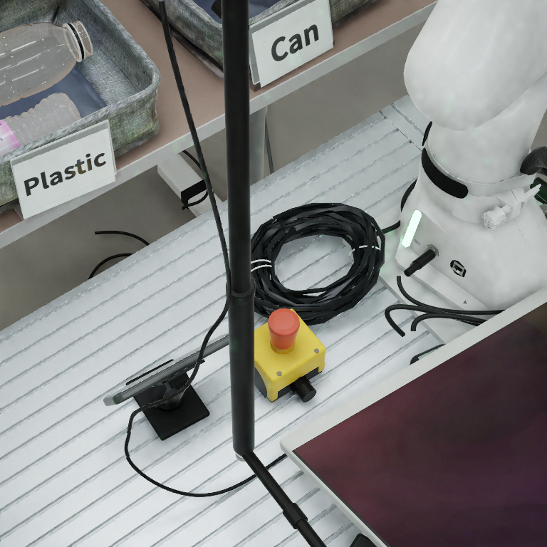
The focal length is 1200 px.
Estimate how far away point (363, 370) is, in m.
1.358
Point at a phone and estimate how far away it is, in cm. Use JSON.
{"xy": [129, 388], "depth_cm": 120.4}
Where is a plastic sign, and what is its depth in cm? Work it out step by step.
Position in the image: (65, 172)
Edge pixels: (17, 192), (113, 152)
Size in pixels = √((113 − 17)² + (192 − 152)²) = 104 px
Physical size ≈ 11.4 cm
Depth = focal length × physical size / size in pixels = 1200 × 11.4 / 104 = 131.5 cm
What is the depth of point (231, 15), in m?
0.729
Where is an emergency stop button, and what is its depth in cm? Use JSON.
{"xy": [281, 336], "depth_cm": 126.8}
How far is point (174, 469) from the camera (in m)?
1.282
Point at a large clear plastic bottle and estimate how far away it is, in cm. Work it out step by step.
Position in the image: (21, 74)
Edge pixels: (26, 24), (50, 86)
Size in pixels = √((50 − 26)² + (86 − 24)²) = 66 px
Physical size ≈ 7.3 cm
Depth = focal length × physical size / size in pixels = 1200 × 7.3 / 66 = 132.7 cm
